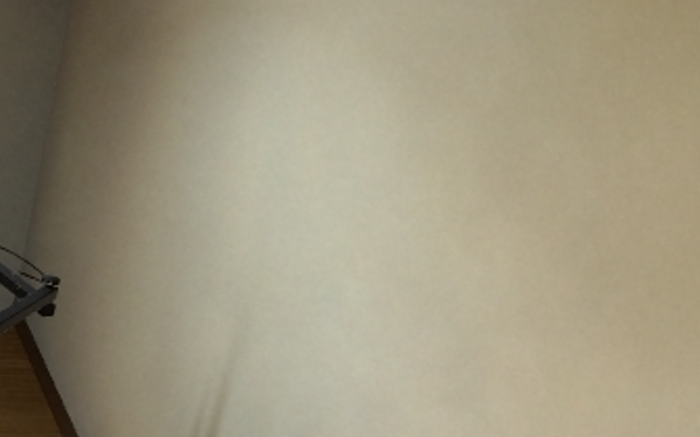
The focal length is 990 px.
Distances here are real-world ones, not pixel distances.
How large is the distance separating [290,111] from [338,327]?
0.587 metres

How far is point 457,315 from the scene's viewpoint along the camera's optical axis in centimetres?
175.5

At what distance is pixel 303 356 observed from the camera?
222.7 cm

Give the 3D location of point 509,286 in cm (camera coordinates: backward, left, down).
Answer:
(-164.1, -26.9, 11.4)

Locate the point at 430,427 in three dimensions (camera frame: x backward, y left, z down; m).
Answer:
(-1.784, -0.148, 0.384)

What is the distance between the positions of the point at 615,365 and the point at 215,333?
4.757ft

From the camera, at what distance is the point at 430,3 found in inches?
76.75

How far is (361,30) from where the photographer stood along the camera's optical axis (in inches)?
85.32

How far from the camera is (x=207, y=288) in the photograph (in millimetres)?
2732

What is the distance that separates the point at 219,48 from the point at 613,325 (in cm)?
170.9

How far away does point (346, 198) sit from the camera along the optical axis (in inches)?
84.22

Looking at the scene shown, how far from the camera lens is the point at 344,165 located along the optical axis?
216.3cm

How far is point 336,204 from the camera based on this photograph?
2.175 m

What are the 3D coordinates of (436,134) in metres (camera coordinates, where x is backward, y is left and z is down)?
(-1.878, -0.166, -0.157)

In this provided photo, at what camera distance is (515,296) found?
63.91 inches

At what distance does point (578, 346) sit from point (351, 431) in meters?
0.682
